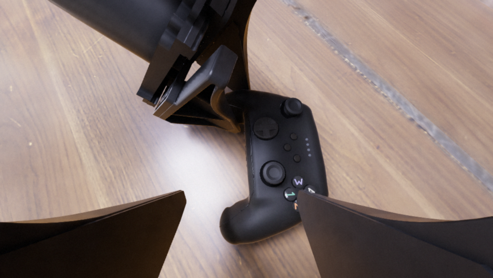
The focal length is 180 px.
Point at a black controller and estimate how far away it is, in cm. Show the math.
Position in the image: (294, 167)
Edge pixels: (272, 235), (279, 94)
Size in the image = sqrt((279 - 272)^2 + (235 - 94)^2) = 141 px
Real size ≈ 13.1 cm
Distance = focal length * real size / size in the image = 180 * 13.1 / 141 = 16.7 cm
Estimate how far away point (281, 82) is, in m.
0.239
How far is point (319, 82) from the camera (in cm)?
24.0
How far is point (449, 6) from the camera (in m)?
0.291
